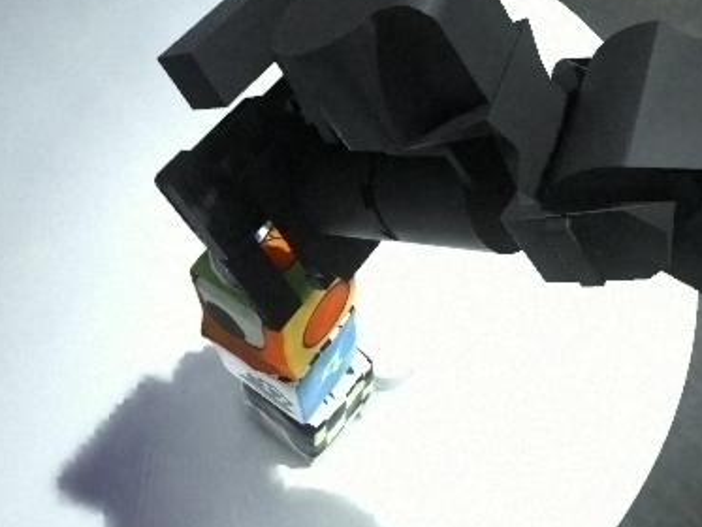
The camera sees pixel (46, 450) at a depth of 68.6 centimetres.
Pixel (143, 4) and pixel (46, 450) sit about 56.4 centimetres from each other.
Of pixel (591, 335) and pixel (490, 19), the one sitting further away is pixel (591, 335).
